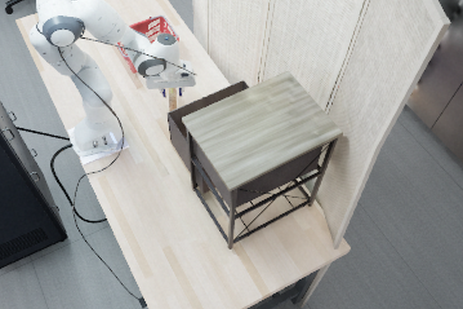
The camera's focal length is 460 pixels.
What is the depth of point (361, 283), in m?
2.459
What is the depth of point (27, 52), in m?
3.355
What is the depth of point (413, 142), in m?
2.931
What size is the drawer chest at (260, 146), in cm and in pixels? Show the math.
True size: about 55.8 cm
Edges: (228, 86), (294, 211)
Size in the image = sqrt((294 - 228)^2 + (211 - 86)^2) = 141 px
